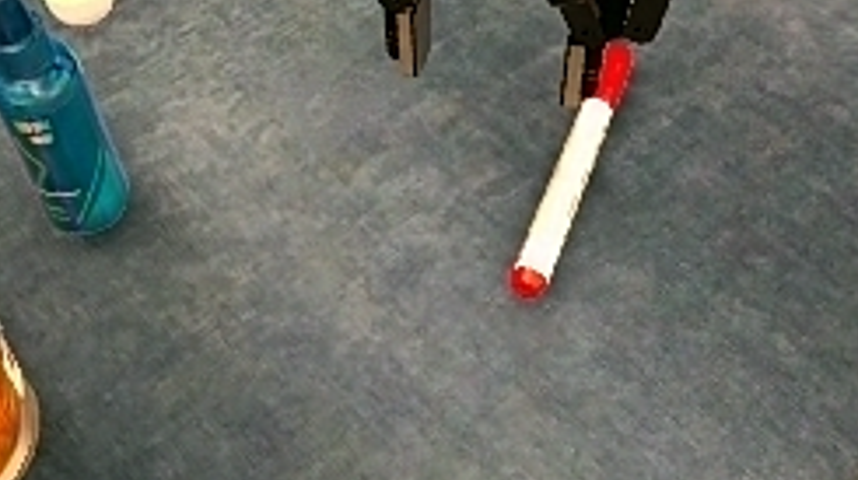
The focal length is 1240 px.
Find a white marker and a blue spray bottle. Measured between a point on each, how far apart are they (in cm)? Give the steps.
White marker: pixel (544, 250), depth ≈ 54.6 cm
Blue spray bottle: pixel (68, 159), depth ≈ 53.9 cm
Offset in the image plane ≈ 21.2 cm
Depth offset = 54.6 - 53.9 = 0.7 cm
Distance = √(offset in the image plane² + depth offset²) = √(21.2² + 0.7²) = 21.2 cm
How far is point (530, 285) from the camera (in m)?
0.539
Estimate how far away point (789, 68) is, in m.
0.618
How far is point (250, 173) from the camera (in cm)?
60.4
